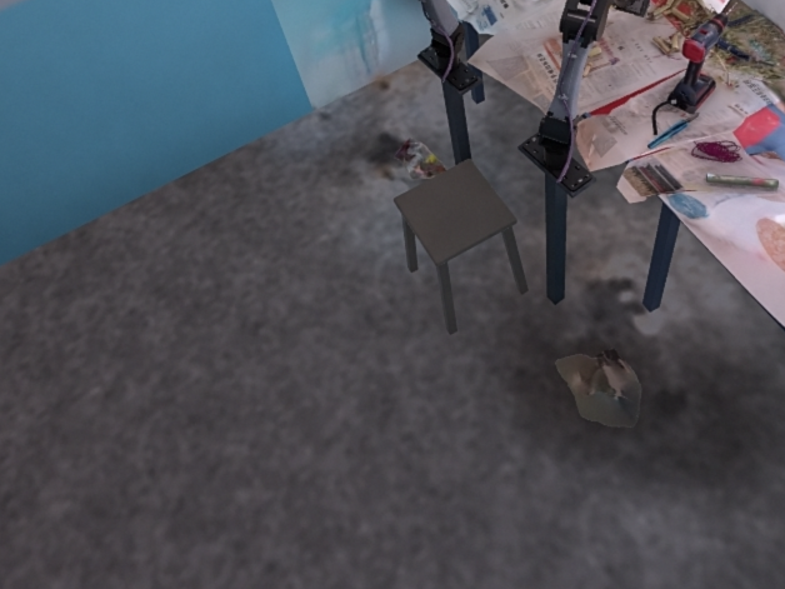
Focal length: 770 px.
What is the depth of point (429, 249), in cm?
226.3
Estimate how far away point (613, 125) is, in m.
2.040
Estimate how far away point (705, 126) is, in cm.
199.4
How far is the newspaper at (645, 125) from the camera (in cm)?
205.6
